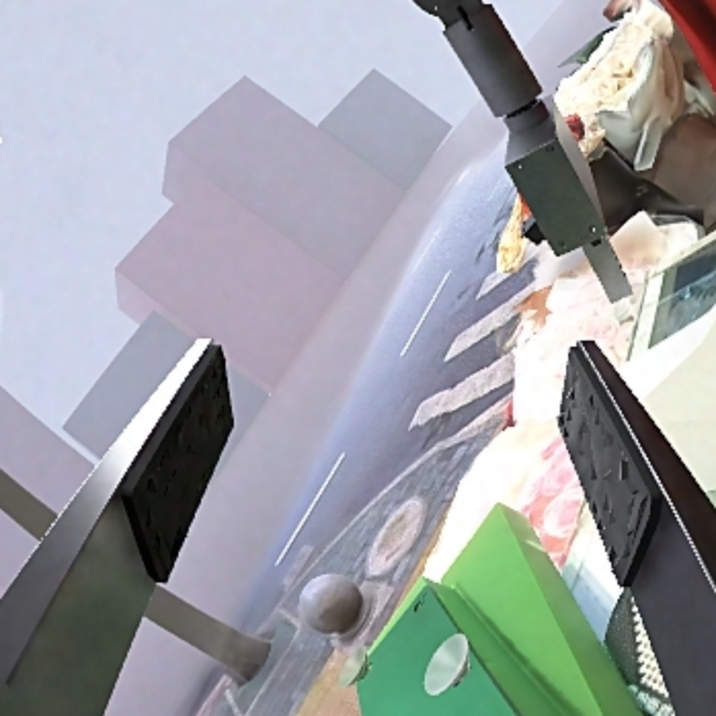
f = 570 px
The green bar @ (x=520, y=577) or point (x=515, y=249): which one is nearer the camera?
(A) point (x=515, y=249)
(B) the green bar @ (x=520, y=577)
(B)

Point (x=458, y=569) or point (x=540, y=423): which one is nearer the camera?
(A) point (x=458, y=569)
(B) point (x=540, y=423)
(A)

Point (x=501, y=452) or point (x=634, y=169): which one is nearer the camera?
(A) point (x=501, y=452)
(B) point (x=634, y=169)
(A)

